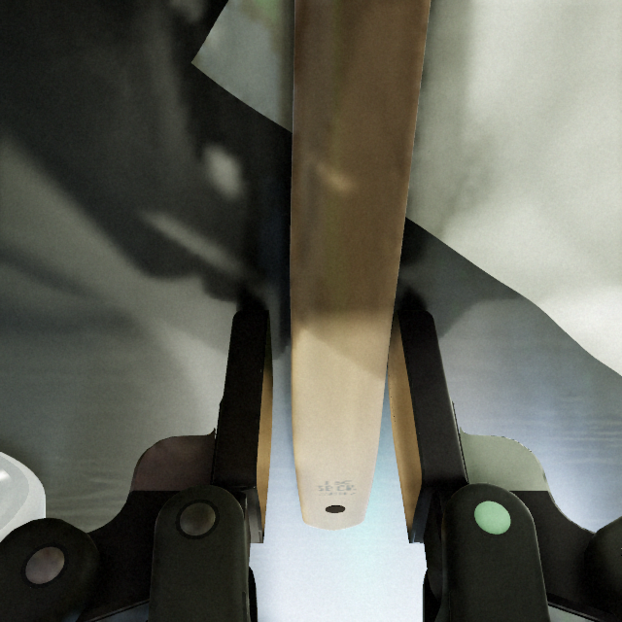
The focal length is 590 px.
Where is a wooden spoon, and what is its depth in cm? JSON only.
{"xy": [349, 351], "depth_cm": 11.6}
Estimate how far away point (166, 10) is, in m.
0.070
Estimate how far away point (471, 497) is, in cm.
8.1
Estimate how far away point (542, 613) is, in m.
0.070
